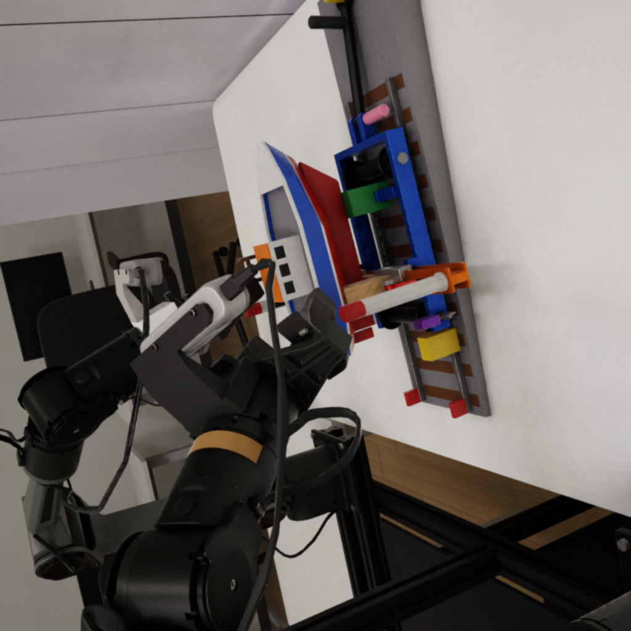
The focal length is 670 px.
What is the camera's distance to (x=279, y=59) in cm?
98.3

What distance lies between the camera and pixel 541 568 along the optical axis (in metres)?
0.692

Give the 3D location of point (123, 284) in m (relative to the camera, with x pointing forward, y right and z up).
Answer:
(0.656, -0.189, 0.031)

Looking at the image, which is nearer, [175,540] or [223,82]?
[175,540]

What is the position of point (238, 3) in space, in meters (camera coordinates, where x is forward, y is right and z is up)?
(0.886, -0.103, 0.415)

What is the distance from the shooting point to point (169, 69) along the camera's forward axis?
108.6 cm

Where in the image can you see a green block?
(355,203)

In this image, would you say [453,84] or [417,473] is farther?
[417,473]

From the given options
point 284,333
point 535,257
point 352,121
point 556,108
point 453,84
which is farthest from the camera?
point 352,121

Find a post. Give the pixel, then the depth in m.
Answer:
[383, 298], 0.571 m

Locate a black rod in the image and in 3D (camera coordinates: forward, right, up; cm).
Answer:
(345, 8), at (69.9, 3.1, 32.2)

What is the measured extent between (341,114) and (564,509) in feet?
2.525

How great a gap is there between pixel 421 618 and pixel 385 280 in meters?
0.552

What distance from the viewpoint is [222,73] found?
1.159 m

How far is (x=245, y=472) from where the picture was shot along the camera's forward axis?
39.6cm

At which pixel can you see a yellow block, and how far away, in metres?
(444,339), 0.698 metres

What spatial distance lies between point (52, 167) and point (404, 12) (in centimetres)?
116.3

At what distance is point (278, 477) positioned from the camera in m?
0.330

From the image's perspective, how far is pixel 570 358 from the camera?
1.925 feet

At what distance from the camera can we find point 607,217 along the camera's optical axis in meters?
0.519

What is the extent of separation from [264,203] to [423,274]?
19.4 cm
